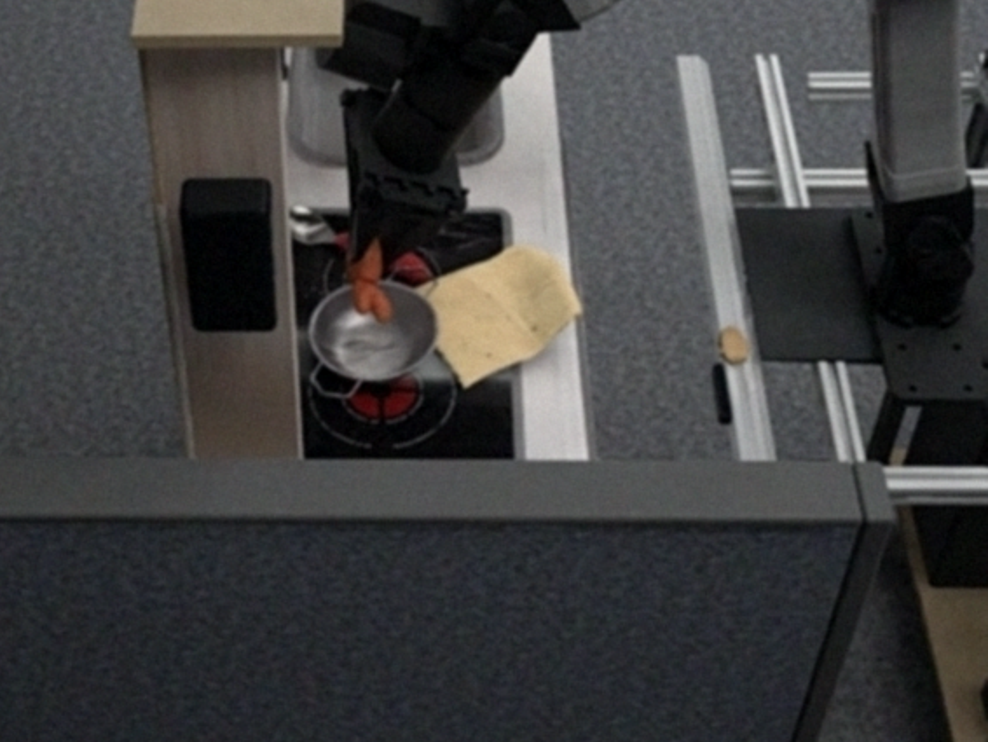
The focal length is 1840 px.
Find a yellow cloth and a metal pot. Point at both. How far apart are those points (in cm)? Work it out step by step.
Yellow cloth: pixel (521, 301), depth ≈ 141.6 cm
Metal pot: pixel (363, 339), depth ≈ 140.3 cm
Offset across the image ≈ 12.5 cm
Depth offset = 141.6 − 140.3 = 1.3 cm
Total distance = √(offset across the image² + depth offset²) = √(12.5² + 1.3²) = 12.6 cm
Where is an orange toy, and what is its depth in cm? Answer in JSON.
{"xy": [363, 288], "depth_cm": 131.9}
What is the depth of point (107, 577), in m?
1.115
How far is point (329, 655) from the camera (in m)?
1.174
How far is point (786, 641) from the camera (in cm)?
114.7
